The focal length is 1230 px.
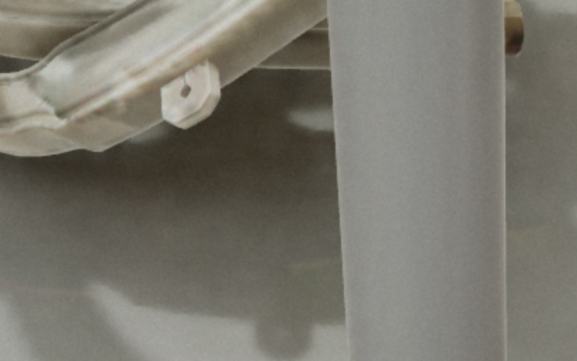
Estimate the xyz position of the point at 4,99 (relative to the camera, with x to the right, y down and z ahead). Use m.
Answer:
(-0.057, -0.016, 0.260)

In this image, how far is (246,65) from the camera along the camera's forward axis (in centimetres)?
23.2

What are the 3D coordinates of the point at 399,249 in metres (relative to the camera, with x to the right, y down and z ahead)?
(0.007, 0.004, 0.075)

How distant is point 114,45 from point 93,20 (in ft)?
0.06

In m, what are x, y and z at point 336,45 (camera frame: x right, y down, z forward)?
(0.003, -0.008, 0.074)

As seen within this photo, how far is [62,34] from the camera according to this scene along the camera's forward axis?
0.26 m

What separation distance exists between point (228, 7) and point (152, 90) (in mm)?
23

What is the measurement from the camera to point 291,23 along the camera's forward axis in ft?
0.74

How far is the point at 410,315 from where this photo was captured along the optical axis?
7.6cm

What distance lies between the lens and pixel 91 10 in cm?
25.9

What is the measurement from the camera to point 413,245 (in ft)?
0.24

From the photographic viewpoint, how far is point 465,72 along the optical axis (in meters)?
0.07

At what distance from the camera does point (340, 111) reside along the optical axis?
7.5 centimetres

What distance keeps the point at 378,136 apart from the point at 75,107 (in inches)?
7.01

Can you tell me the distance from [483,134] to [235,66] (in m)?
0.16

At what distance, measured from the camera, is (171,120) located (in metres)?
0.23
